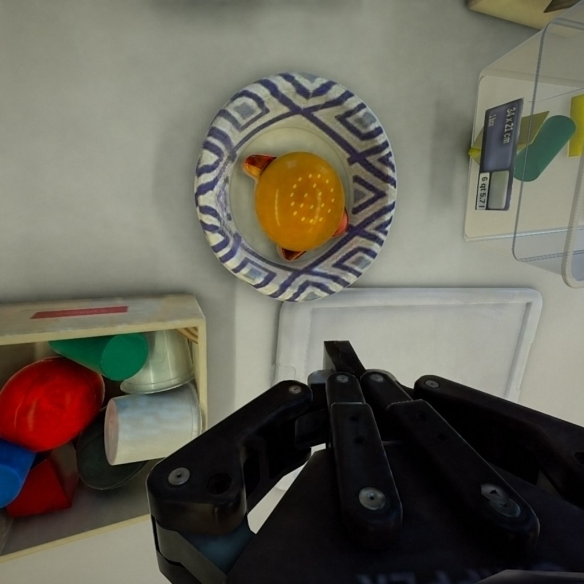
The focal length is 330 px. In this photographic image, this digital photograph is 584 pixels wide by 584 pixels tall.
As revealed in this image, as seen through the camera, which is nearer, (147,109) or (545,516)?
(545,516)

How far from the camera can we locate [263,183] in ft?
0.753

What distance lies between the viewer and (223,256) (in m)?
0.216

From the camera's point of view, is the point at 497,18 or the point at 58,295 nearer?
the point at 58,295

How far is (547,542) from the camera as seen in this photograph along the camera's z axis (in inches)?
2.57

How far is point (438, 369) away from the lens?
1.210 ft

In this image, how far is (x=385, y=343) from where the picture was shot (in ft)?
1.082

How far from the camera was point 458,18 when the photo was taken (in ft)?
0.927

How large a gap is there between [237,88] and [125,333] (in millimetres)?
179

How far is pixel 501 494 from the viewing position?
6.8cm

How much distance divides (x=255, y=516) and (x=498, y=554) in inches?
12.66

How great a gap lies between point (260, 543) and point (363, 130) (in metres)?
0.245

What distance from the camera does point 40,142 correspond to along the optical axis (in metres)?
0.197

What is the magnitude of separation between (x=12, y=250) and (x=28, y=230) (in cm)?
1.6

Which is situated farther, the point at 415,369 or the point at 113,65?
the point at 415,369

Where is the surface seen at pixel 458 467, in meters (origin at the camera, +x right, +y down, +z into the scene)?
(0.038, 0.040, 0.076)

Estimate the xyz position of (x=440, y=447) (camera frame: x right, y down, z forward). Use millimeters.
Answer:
(36, 38, 82)
